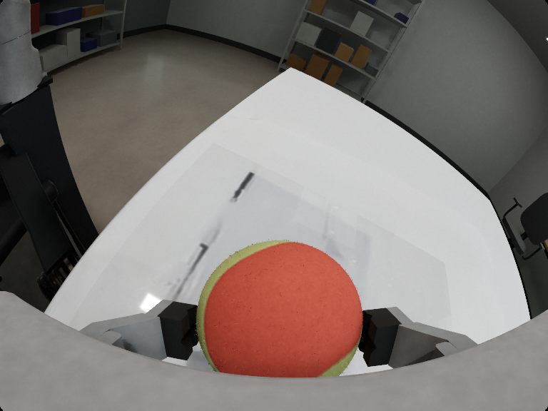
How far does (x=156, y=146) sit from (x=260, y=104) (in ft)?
3.743

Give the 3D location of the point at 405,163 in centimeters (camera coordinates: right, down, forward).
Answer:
(26.7, -8.6, 41.9)

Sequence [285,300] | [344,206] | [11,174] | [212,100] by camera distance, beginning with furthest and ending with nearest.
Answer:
[212,100] → [11,174] → [344,206] → [285,300]

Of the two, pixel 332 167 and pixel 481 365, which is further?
pixel 332 167

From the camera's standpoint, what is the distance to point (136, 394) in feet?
0.079

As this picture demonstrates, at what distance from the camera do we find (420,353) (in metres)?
0.054

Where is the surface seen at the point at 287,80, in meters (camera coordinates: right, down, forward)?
(0.031, -0.283, 0.477)

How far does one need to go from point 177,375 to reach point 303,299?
0.132 feet

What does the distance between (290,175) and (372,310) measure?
20.0cm

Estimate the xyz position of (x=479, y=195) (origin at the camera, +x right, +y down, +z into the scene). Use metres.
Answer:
(0.672, -0.031, 0.557)

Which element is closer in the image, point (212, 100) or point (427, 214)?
point (427, 214)

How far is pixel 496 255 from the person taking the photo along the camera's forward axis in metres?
0.366

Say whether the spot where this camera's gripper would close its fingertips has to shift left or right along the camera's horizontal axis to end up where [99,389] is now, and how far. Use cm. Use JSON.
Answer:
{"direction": "left", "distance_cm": 3.1}

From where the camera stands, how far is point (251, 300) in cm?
6.3

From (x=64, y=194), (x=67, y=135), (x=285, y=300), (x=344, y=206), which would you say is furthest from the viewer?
(x=67, y=135)

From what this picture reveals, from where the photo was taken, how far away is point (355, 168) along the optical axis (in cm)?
32.6

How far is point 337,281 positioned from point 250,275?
0.028 meters

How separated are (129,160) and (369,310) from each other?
1365mm

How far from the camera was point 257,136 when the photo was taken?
29.0 cm

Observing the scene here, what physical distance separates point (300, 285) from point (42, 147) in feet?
2.301

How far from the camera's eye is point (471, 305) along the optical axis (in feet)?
0.769

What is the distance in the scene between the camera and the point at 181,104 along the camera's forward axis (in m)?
1.603

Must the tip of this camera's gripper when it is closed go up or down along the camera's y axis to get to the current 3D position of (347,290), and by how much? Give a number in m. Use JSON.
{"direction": "up", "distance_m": 0.020}

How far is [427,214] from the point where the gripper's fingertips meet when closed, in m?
0.348

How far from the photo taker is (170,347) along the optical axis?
6.8 centimetres

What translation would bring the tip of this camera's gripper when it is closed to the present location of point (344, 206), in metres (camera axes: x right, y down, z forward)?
(0.079, -0.046, 0.176)

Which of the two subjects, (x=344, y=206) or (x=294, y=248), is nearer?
(x=294, y=248)
